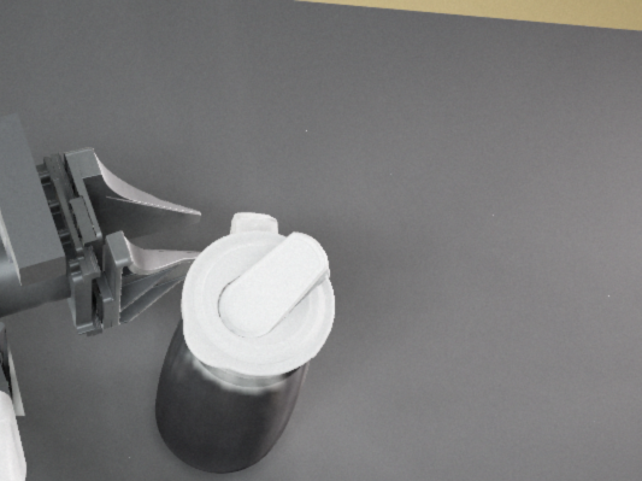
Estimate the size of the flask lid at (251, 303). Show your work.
Real size ≈ 8.7 cm
Endpoints: (181, 303), (334, 303)
Apparent size = 334 - 181 = 153 px
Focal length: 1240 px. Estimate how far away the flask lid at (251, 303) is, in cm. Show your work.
Depth = focal length × real size / apparent size = 1240 × 8.7 / 153 = 70.5 cm
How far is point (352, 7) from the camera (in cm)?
106.6
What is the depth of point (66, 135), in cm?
98.4
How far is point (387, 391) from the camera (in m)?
0.93
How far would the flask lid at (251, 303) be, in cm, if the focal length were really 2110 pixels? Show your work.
Depth = focal length × real size / apparent size = 2110 × 8.7 / 153 = 120.0 cm
